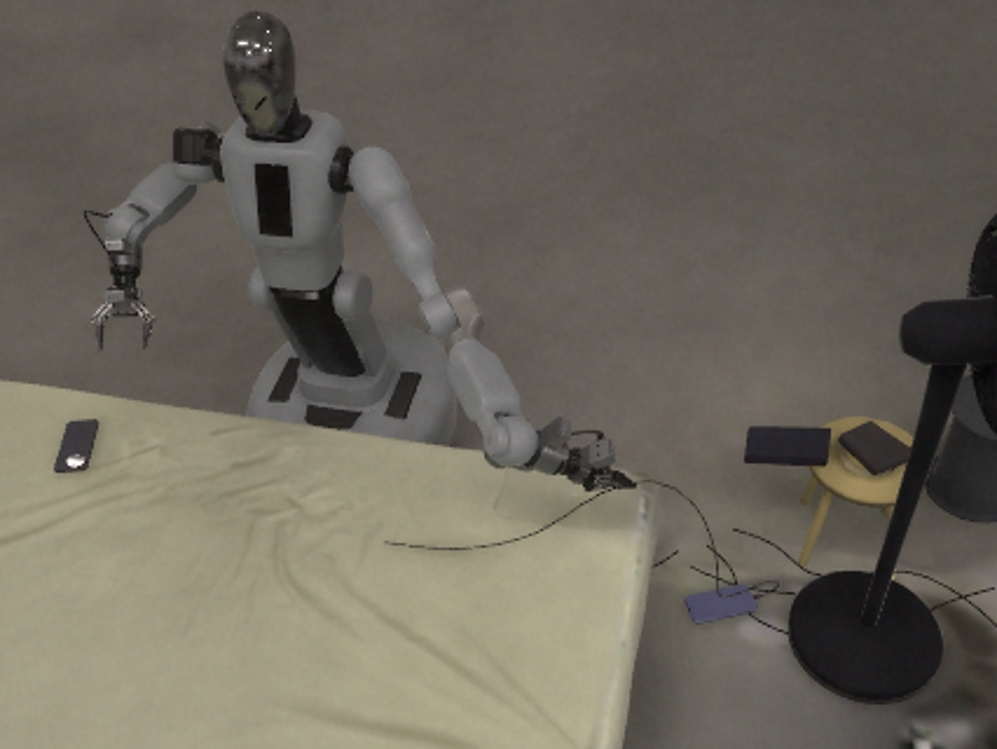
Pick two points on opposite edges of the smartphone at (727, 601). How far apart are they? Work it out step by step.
Physical size ≈ 16.9 cm
Endpoints: (688, 610), (753, 596)
Apparent size = √((753 - 688)² + (610 - 596)²) = 66 px
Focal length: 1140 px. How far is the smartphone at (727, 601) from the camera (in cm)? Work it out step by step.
Depth = focal length × physical size / apparent size = 1140 × 16.9 / 66 = 291.9 cm
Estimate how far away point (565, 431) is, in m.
2.127
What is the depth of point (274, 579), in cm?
241.7
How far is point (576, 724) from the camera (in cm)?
213.0
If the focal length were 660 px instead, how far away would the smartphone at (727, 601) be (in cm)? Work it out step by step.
Depth = focal length × physical size / apparent size = 660 × 16.9 / 66 = 169.0 cm
